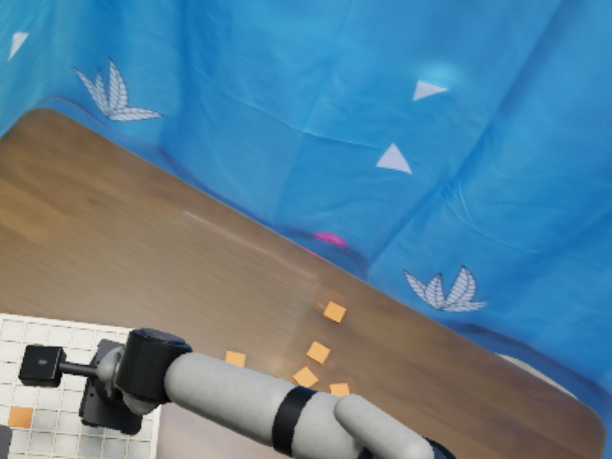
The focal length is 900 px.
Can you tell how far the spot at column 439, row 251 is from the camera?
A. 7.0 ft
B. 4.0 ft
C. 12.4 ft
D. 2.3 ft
B

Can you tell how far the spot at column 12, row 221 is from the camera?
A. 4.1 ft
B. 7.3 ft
A

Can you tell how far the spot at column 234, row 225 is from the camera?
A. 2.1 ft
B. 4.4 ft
B

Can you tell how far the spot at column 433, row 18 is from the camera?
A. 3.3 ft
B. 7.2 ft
A

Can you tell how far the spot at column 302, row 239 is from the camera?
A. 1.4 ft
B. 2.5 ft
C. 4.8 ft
C

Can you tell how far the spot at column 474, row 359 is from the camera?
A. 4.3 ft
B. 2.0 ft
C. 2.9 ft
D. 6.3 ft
A

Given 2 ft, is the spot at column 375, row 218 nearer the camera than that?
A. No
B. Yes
A

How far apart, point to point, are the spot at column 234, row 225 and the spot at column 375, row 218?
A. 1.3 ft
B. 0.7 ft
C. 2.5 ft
B

